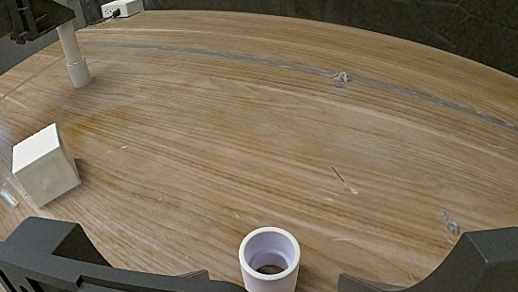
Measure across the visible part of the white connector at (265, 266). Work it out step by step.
Physical size ≈ 3.0 cm
Edge pixels: (240, 266), (298, 266)
Apparent size = 298 - 240 = 58 px
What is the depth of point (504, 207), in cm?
21.6
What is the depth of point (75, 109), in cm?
35.1
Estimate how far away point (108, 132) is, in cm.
30.7
